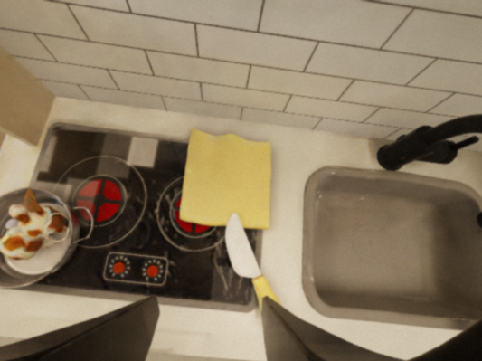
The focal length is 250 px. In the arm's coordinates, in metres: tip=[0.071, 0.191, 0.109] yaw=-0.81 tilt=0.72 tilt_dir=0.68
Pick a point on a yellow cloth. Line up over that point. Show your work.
Yellow cloth: at (211, 185)
Where the gripper would land: (214, 268)
Offset right in the picture ≈ -0.007 m
Offset up in the picture ≈ 0.096 m
Picture right, in the arm's axes = (cos(yaw), sin(yaw)) = (cos(-0.81), sin(-0.81)) = (0.689, -0.724)
Picture up, in the arm's axes = (-sin(yaw), cos(yaw)) = (0.724, 0.689)
Move = offset right · picture right + offset up · picture up = -0.007 · (0.689, -0.724) + 0.096 · (0.724, 0.689) = (0.065, 0.071) m
New position = tip + move = (0.071, 0.191) + (0.065, 0.071) = (0.136, 0.262) m
Distance to move = √(0.065² + 0.071²) = 0.096 m
Lined up before the move (within 0.02 m)? 0.096 ≥ 0.02, so no
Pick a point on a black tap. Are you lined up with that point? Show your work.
Black tap: at (458, 146)
Where the gripper would land: (214, 268)
Offset right in the picture ≈ 0.273 m
Offset up in the picture ≈ 0.135 m
Picture right, in the arm's axes = (cos(yaw), sin(yaw)) = (cos(-0.81), sin(-0.81)) = (0.689, -0.724)
Picture up, in the arm's axes = (-sin(yaw), cos(yaw)) = (0.724, 0.689)
Move = offset right · picture right + offset up · picture up = 0.273 · (0.689, -0.724) + 0.135 · (0.724, 0.689) = (0.286, -0.105) m
New position = tip + move = (0.071, 0.191) + (0.286, -0.105) = (0.357, 0.086) m
Distance to move = √(0.286² + (-0.105)²) = 0.305 m
Lined up (within 0.02 m)? 0.305 ≥ 0.02, so no
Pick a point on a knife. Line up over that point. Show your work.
Knife: at (234, 234)
Where the gripper would land: (214, 268)
Offset right in the picture ≈ 0.022 m
Offset up in the picture ≈ 0.038 m
Picture right, in the arm's axes = (cos(yaw), sin(yaw)) = (cos(-0.81), sin(-0.81)) = (0.689, -0.724)
Picture up, in the arm's axes = (-sin(yaw), cos(yaw)) = (0.724, 0.689)
Move = offset right · picture right + offset up · picture up = 0.022 · (0.689, -0.724) + 0.038 · (0.724, 0.689) = (0.043, 0.010) m
New position = tip + move = (0.071, 0.191) + (0.043, 0.010) = (0.114, 0.201) m
Distance to move = √(0.043² + 0.010²) = 0.044 m
Lined up before the move (within 0.02 m)? 0.044 ≥ 0.02, so no
